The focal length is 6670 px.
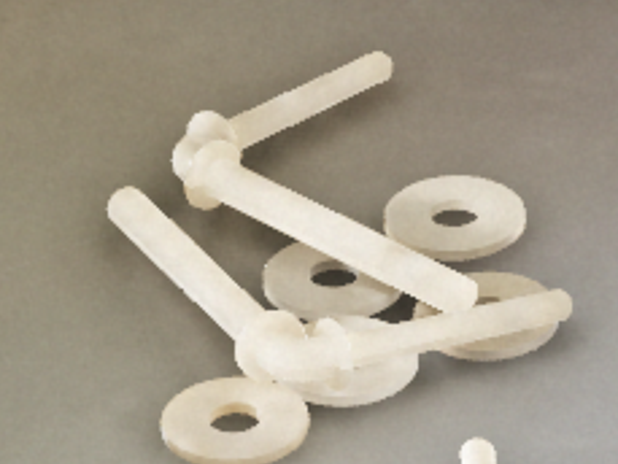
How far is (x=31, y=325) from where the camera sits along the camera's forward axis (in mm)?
1337

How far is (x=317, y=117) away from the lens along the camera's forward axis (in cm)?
139.9

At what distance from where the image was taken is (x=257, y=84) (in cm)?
141.1

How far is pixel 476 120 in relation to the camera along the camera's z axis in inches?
54.94

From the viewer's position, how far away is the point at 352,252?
133.7cm

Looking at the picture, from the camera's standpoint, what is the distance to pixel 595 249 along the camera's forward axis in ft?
4.434

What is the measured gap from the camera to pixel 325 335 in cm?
130.2

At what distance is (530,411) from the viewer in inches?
51.31

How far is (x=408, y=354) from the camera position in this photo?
4.294 ft
